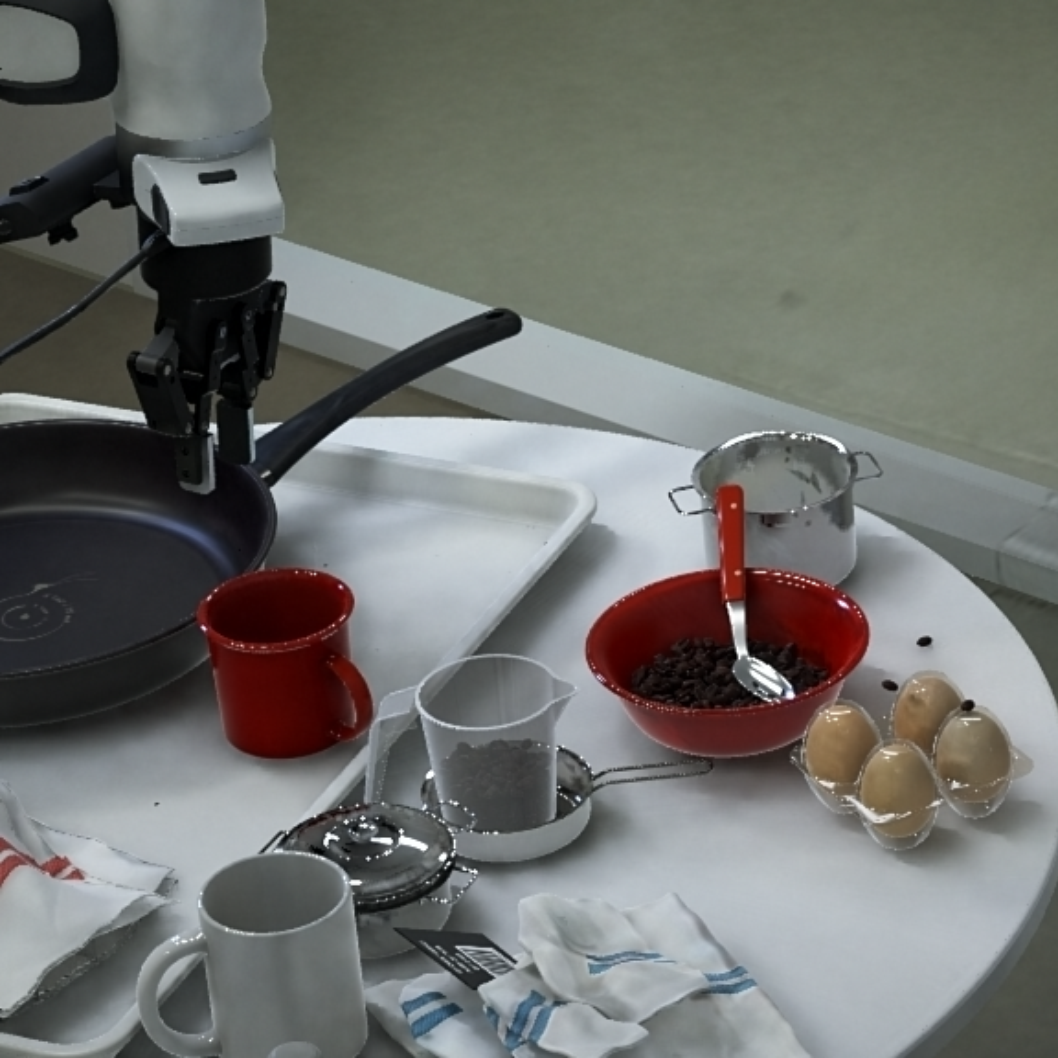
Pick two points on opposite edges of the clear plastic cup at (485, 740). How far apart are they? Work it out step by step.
Physical span ~ 10.4 cm
Opposite edges: (374, 718), (556, 754)
Span in pixels = sqrt((556 - 374)**2 + (754 - 718)**2) = 186 px
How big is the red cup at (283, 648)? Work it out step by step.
Physical span ~ 11.5 cm
Opposite edges: (267, 569), (305, 756)
Span in pixels = sqrt((305 - 267)**2 + (756 - 569)**2) = 191 px
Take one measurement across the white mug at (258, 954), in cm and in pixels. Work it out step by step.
Physical span ~ 11.0 cm
Opposite edges: (150, 954), (359, 954)
Span in pixels = 359 - 150 = 209 px
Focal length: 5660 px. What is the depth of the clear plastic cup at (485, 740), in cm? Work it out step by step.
Distance = focal length * physical span / span in pixels = 5660 * 10.4 / 186 = 316.5 cm
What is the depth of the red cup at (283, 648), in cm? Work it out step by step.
Distance = focal length * physical span / span in pixels = 5660 * 11.5 / 191 = 340.8 cm
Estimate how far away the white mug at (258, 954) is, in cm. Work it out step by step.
Distance = focal length * physical span / span in pixels = 5660 * 11.0 / 209 = 297.9 cm
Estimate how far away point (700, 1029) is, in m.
2.974
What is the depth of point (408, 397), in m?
5.191
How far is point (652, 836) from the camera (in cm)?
318.7
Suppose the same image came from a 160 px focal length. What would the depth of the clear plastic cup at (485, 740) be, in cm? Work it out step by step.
Distance = focal length * physical span / span in pixels = 160 * 10.4 / 186 = 8.9 cm
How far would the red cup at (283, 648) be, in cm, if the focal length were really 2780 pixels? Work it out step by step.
Distance = focal length * physical span / span in pixels = 2780 * 11.5 / 191 = 167.4 cm
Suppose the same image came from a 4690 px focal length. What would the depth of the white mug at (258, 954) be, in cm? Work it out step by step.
Distance = focal length * physical span / span in pixels = 4690 * 11.0 / 209 = 246.8 cm
